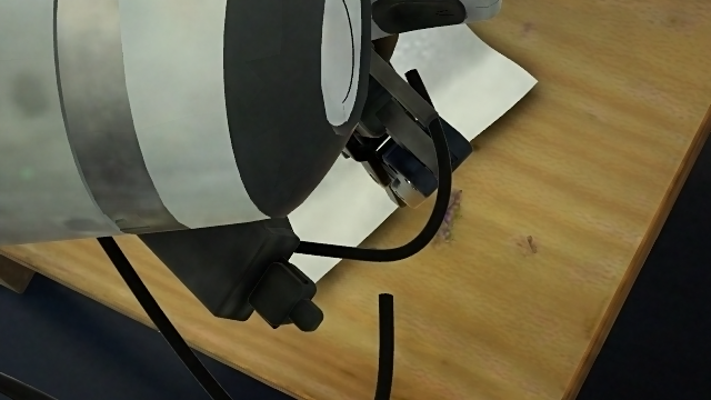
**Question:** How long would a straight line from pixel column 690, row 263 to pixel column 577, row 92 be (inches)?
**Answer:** Around 21.4 inches, point to point.

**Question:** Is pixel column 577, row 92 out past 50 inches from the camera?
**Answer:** no

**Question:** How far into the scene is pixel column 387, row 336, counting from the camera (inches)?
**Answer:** 26.6 inches from the camera.

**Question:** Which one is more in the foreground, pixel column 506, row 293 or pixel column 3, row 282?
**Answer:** Pixel column 506, row 293.

